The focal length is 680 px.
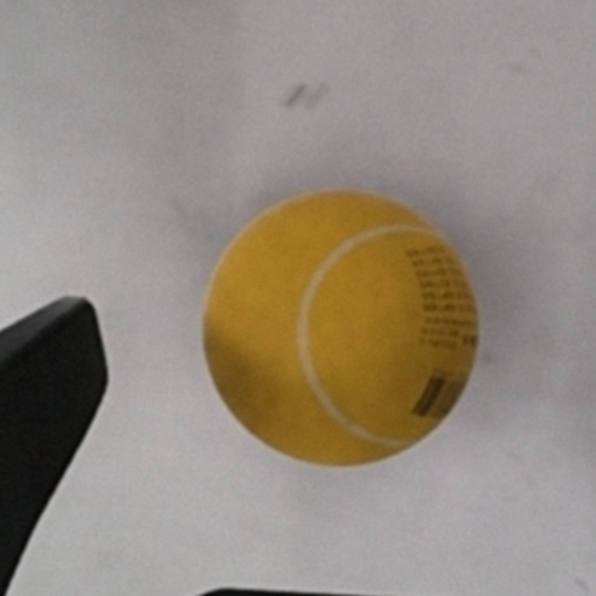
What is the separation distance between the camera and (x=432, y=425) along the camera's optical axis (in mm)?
131

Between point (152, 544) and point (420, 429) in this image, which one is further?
point (152, 544)

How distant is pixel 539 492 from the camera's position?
178 millimetres

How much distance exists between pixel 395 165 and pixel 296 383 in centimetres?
7.3

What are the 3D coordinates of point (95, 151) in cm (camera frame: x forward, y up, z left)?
(17.3, 3.7, 5.0)

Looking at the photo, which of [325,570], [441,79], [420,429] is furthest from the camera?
[325,570]

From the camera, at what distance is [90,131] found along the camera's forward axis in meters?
0.173

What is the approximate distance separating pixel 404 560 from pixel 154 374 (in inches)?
3.32

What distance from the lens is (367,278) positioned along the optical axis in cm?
11.8

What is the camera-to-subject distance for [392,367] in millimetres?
118

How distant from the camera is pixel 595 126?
0.536 ft

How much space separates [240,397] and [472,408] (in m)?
0.075

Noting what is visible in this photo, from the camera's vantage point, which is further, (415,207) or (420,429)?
(415,207)

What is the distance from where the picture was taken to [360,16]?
164 millimetres

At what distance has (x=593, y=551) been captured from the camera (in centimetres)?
17.9

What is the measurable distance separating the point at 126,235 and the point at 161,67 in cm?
4.2

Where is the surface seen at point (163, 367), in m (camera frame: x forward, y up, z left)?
(0.180, -0.018, 0.035)
